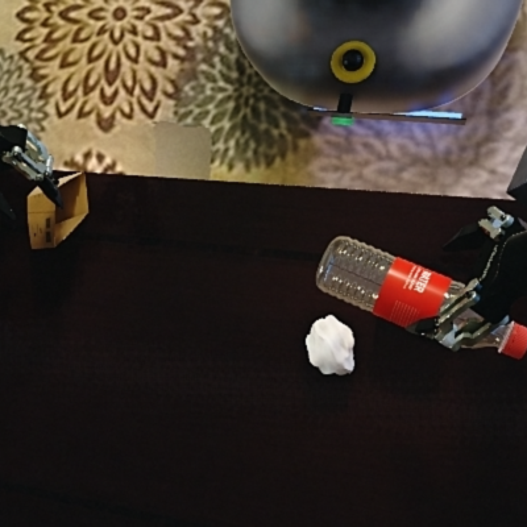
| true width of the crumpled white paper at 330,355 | 46 mm |
